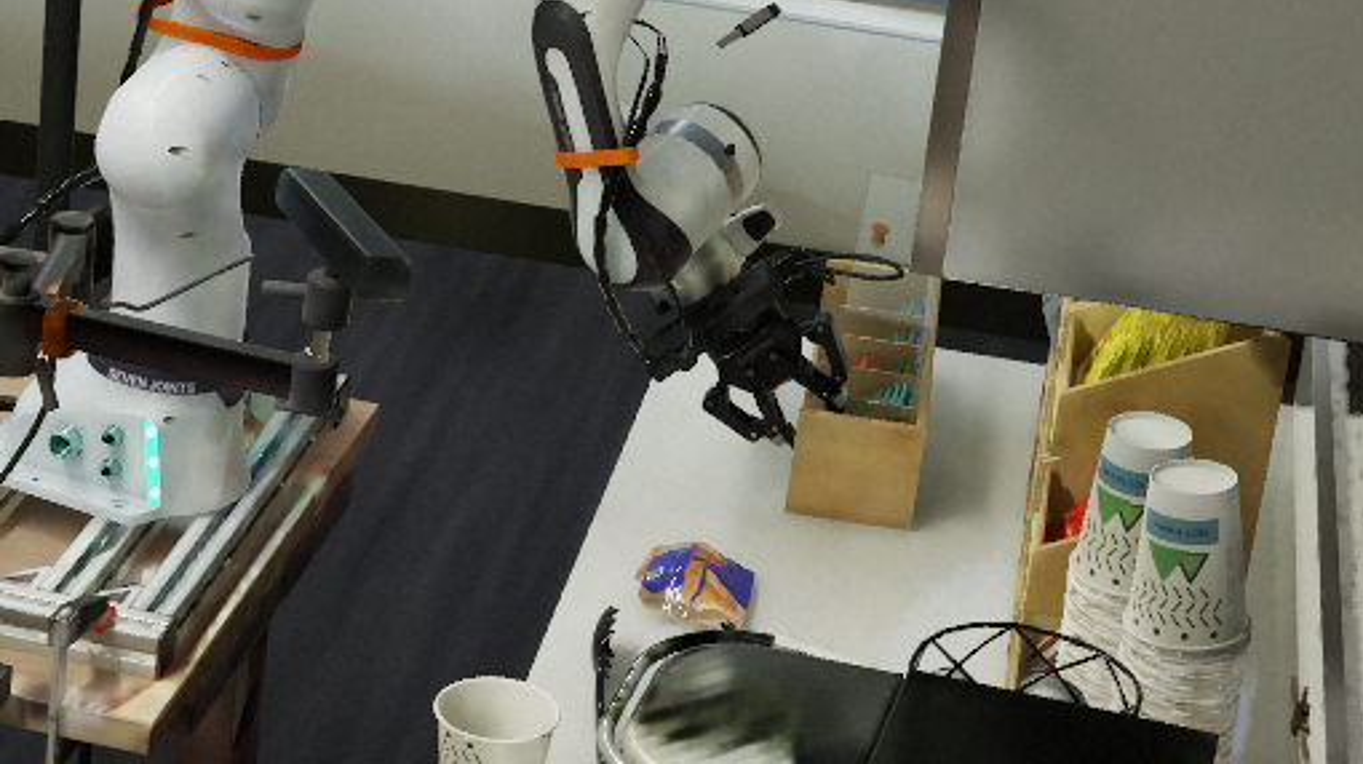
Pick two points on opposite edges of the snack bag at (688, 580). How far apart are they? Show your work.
Real size ≈ 9.4 cm
Edge pixels: (639, 568), (750, 596)
Size in pixels = √((750 − 639)² + (596 − 568)²) = 114 px
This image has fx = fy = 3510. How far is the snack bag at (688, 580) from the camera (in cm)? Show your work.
Distance from the camera = focal length × real size ÷ size in pixels = 3510 × 9.4 ÷ 114 = 289.4 cm
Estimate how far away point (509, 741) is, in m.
2.412
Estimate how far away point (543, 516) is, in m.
4.870
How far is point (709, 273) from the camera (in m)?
2.976
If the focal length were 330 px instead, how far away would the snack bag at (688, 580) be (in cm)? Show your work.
Distance from the camera = focal length × real size ÷ size in pixels = 330 × 9.4 ÷ 114 = 27.2 cm
